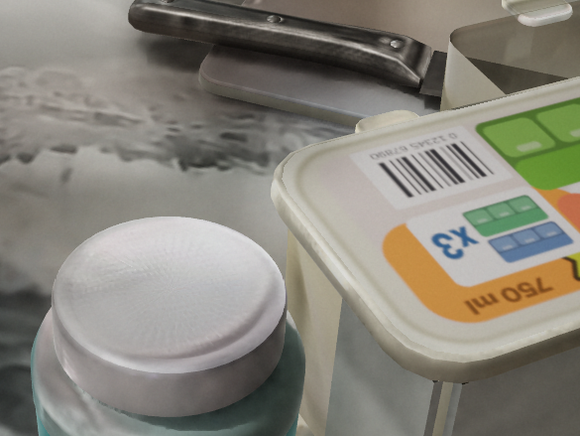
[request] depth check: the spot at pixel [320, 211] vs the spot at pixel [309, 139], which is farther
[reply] the spot at pixel [309, 139]
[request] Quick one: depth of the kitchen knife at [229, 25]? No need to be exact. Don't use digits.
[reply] twenty-one inches
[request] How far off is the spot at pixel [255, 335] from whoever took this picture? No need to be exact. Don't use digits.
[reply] eleven inches
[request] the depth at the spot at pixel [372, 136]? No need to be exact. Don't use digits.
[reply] fourteen inches
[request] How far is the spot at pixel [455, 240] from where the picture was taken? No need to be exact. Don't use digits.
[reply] thirteen inches
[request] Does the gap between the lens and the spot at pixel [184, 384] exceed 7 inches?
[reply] yep
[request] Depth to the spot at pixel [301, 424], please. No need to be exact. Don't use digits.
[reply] fifteen inches
